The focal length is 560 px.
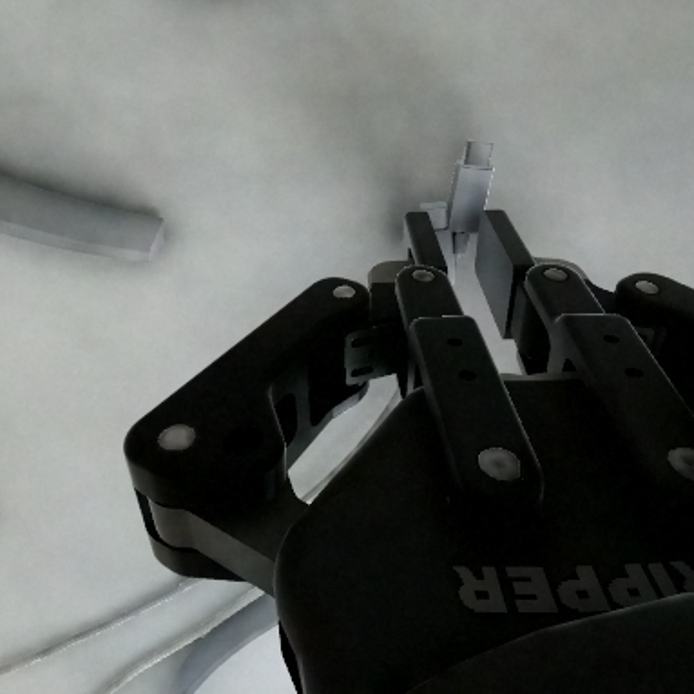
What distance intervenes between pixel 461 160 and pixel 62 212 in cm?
11.8

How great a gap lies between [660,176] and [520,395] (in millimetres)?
112

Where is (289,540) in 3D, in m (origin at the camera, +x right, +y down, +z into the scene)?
(-0.007, 0.024, 0.078)

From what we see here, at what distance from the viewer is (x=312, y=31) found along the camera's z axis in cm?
13.7

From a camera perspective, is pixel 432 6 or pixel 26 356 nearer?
pixel 432 6

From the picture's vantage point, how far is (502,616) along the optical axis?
67 mm

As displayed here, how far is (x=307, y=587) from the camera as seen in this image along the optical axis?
0.07 meters

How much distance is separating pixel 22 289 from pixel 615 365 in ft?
0.59

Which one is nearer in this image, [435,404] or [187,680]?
[435,404]

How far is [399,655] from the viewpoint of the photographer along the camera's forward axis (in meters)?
0.07

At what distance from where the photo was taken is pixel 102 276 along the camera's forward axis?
0.18 metres

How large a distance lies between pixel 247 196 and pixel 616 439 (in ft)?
0.41

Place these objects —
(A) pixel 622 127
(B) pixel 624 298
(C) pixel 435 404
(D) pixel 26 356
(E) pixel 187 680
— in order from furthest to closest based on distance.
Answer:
(E) pixel 187 680
(D) pixel 26 356
(A) pixel 622 127
(B) pixel 624 298
(C) pixel 435 404

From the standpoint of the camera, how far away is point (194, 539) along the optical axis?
90 mm

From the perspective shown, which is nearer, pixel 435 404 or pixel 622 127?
pixel 435 404

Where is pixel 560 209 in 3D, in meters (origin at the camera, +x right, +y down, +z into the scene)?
(0.068, -0.044, 0.170)

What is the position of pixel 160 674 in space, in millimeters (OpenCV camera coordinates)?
(-102, 176, 340)

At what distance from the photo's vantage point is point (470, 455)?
76 millimetres

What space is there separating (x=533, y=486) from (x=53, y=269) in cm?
16.7

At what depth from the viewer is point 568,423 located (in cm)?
9.1

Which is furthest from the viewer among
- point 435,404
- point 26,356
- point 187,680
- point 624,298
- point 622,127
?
point 187,680

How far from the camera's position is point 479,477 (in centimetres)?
7.4

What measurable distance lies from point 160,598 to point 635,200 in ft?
0.89
